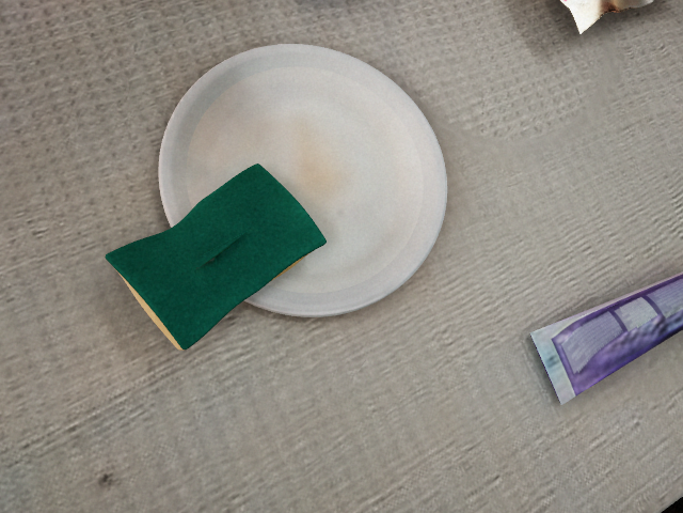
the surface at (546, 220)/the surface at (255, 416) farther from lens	surface at (546, 220)
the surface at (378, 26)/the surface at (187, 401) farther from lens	surface at (378, 26)
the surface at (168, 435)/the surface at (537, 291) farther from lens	surface at (537, 291)
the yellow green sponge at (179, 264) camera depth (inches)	9.8
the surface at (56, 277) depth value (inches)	10.8
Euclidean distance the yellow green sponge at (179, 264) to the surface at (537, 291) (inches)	9.2
